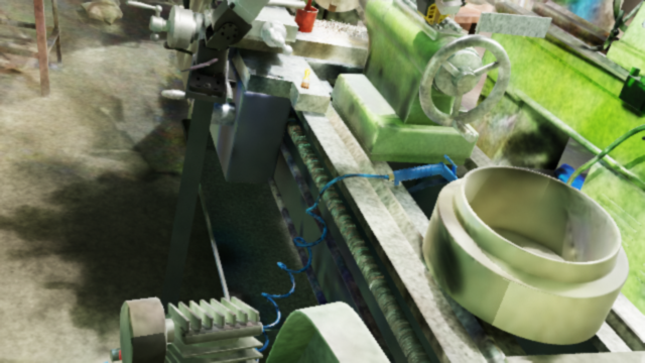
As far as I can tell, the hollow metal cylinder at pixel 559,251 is 1.2 m from the camera.
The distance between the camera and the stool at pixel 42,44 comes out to 2.9 m.
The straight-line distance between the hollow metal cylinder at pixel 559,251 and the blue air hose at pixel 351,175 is 0.4 m.
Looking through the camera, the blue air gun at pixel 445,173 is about 1.4 m away.
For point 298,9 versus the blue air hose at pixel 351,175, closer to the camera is the blue air hose at pixel 351,175.
